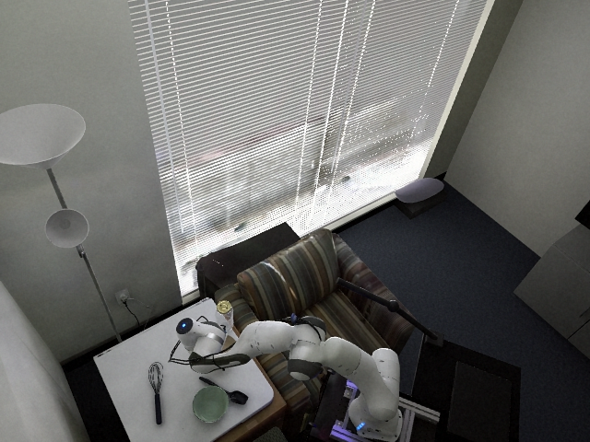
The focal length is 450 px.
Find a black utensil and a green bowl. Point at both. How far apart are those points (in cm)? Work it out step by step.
Black utensil: at (233, 396), depth ≈ 198.3 cm
Green bowl: at (213, 401), depth ≈ 195.9 cm
Difference across the image ≈ 8.6 cm
Depth difference = 198.3 - 195.9 = 2.4 cm
Straight-line distance = √(difference across the image² + depth difference²) = √(8.6² + 2.4²) = 8.9 cm
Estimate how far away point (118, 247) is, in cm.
223.3
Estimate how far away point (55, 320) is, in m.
2.32
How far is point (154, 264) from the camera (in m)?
2.49
